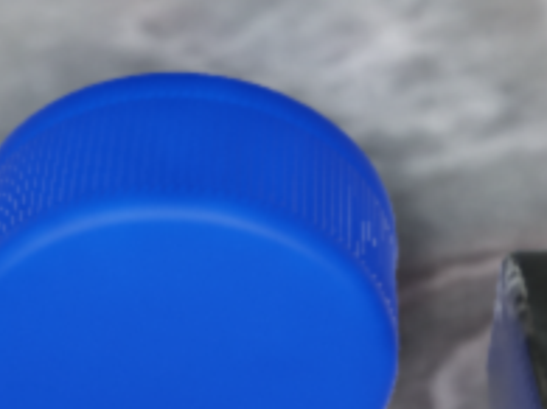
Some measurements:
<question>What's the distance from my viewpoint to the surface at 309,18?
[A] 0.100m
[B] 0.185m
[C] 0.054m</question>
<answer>[A]</answer>
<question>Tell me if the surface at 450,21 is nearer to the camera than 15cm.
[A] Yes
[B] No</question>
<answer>[A]</answer>
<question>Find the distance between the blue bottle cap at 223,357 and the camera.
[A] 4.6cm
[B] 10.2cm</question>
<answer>[B]</answer>
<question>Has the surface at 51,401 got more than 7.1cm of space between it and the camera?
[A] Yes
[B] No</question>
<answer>[A]</answer>
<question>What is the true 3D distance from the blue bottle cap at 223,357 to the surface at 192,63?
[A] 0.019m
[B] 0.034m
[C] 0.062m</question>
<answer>[A]</answer>
